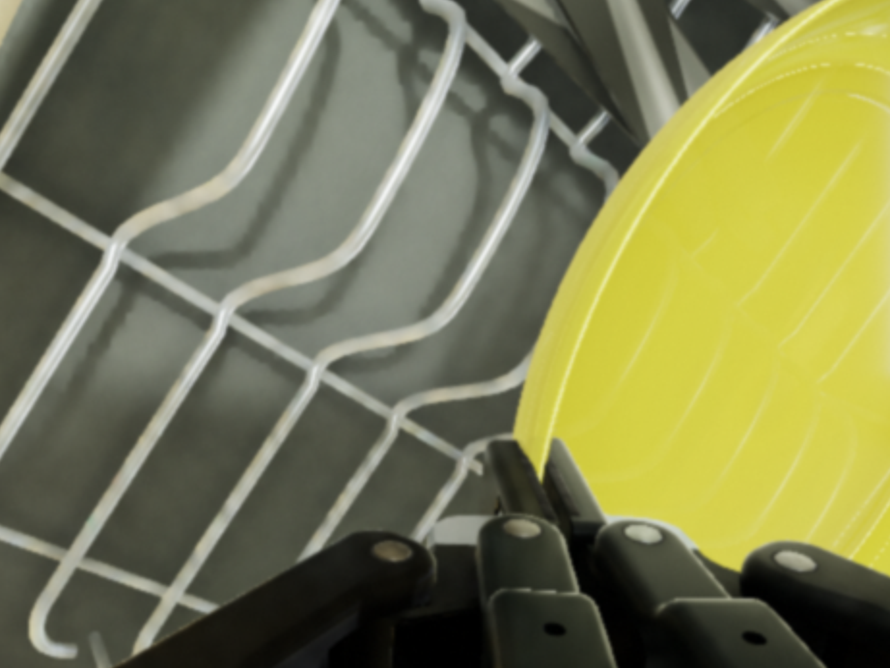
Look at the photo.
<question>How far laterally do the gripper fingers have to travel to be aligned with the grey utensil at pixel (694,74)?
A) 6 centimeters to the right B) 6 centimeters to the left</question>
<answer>A</answer>
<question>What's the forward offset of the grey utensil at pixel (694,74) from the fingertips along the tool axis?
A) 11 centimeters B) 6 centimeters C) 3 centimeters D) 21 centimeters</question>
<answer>A</answer>
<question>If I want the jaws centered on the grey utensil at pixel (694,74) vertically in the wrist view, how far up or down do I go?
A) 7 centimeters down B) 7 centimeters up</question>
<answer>B</answer>
